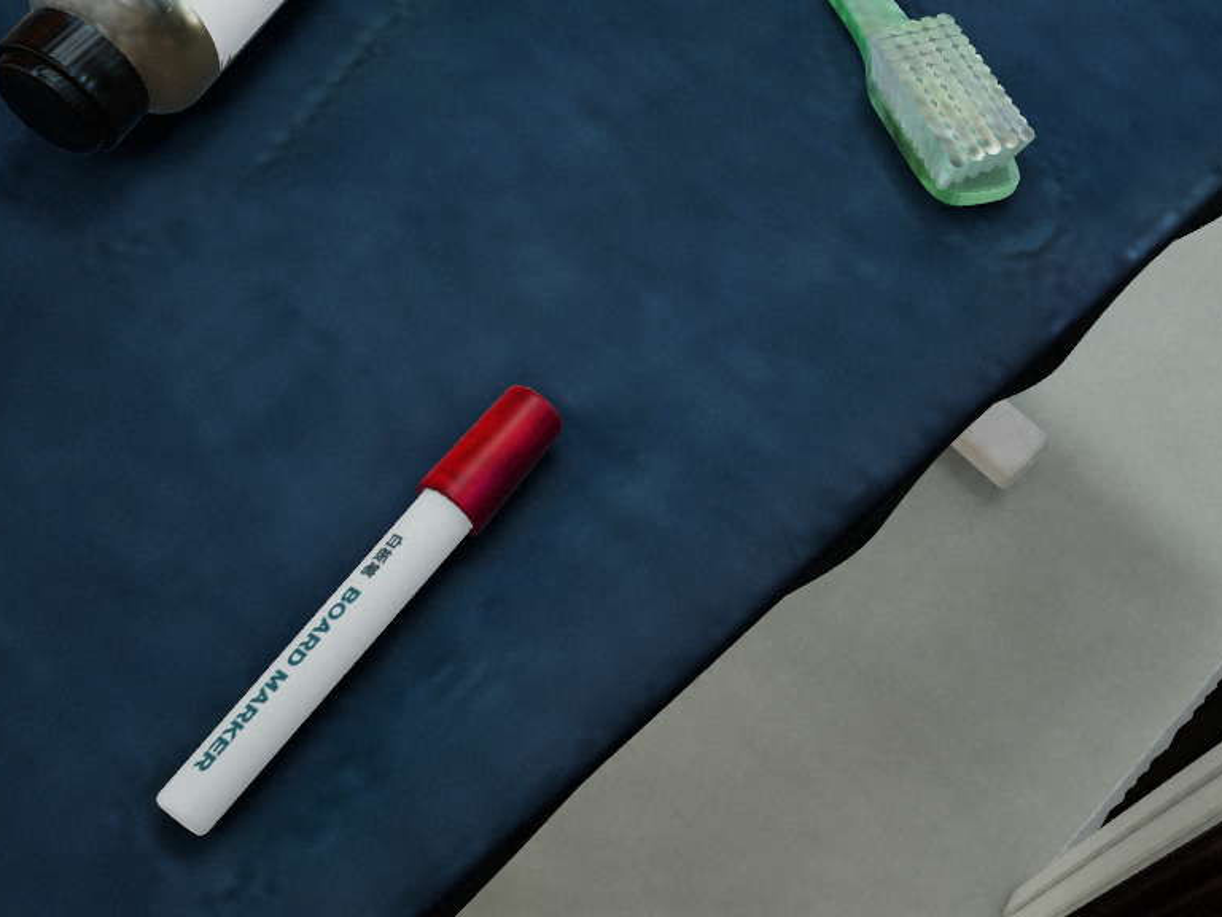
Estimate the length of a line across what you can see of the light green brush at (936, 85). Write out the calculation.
Real span ≈ 3.8 cm
Edges: (883, 123), (980, 56)
Span in pixels = √((980 − 883)² + (123 − 56)²) = 118 px
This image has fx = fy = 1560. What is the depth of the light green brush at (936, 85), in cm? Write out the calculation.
Distance = focal length × real span ÷ span in pixels = 1560 × 3.8 ÷ 118 = 50.2 cm
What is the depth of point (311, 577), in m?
0.417
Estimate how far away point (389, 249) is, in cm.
46.7
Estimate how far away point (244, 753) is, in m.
0.379
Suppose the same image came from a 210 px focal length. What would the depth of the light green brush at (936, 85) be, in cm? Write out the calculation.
Distance = focal length × real span ÷ span in pixels = 210 × 3.8 ÷ 118 = 6.8 cm
